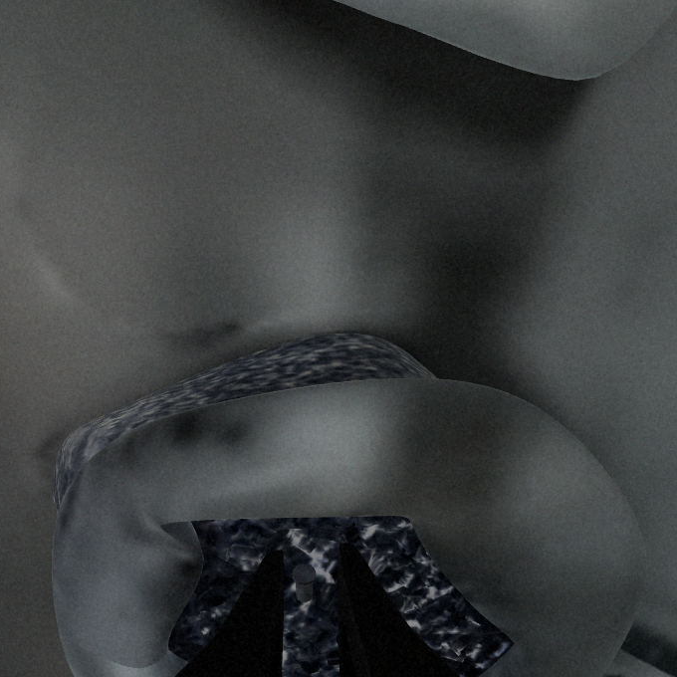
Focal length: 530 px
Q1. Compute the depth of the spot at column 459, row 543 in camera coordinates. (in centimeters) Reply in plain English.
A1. Measured from the camera, the spot at column 459, row 543 is 9.8 cm away.

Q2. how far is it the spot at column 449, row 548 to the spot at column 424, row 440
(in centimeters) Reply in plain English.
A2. The spot at column 449, row 548 and the spot at column 424, row 440 are 2.5 cm apart.

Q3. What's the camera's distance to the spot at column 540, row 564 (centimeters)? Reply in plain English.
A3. The depth of the spot at column 540, row 564 is 10.3 cm.

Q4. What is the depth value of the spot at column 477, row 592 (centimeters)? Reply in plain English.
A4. Relative to the camera, the spot at column 477, row 592 sits at a depth of 10.7 cm.

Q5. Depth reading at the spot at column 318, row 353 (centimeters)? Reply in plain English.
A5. Judging by eye, the spot at column 318, row 353 is 13.3 cm from the camera.

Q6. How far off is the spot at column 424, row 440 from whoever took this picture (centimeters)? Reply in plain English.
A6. Along the camera's viewing axis, the spot at column 424, row 440 is 9.0 cm out.

